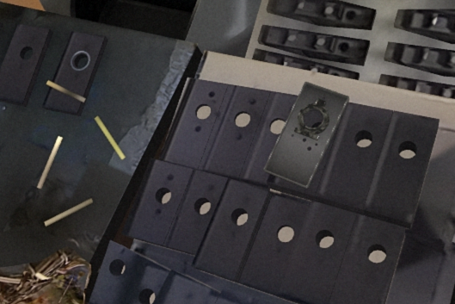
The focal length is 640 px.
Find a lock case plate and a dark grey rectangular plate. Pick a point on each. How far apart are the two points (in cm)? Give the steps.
Lock case plate: pixel (297, 162), depth ≈ 67.8 cm
Dark grey rectangular plate: pixel (315, 271), depth ≈ 64.1 cm
Gap in the image plane ≈ 11.4 cm
Depth gap = 67.8 − 64.1 = 3.7 cm
Straight-line distance = √(gap in the image plane² + depth gap²) = √(11.4² + 3.7²) = 12.0 cm
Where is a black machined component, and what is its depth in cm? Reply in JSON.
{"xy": [408, 56], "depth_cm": 81.5}
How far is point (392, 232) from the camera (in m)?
0.631
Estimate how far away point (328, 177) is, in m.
0.668
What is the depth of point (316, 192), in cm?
66.9
